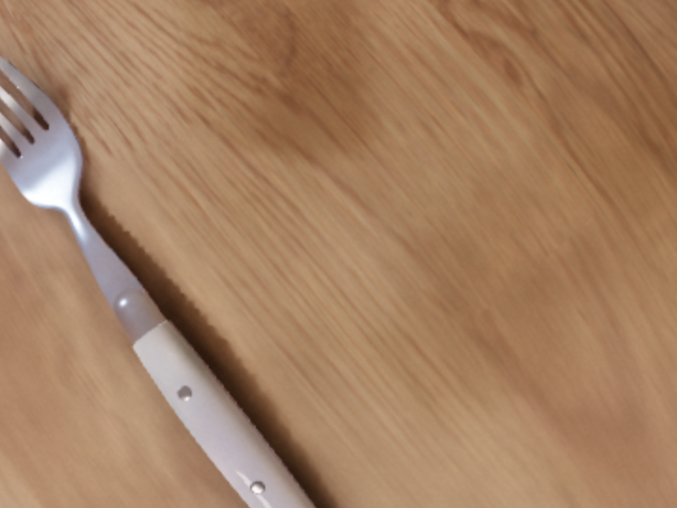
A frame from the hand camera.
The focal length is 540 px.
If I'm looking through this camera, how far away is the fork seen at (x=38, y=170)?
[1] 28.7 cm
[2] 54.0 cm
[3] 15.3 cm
3
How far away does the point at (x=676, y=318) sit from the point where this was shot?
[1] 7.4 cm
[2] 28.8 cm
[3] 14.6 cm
3
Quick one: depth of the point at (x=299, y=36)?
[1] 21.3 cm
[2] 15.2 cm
2
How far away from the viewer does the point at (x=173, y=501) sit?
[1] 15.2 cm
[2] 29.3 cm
1
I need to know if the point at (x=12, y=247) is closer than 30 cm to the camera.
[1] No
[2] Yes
2
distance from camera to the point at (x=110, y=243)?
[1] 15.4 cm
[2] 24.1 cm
1
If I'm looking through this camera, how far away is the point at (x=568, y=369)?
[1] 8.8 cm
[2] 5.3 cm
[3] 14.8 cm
3
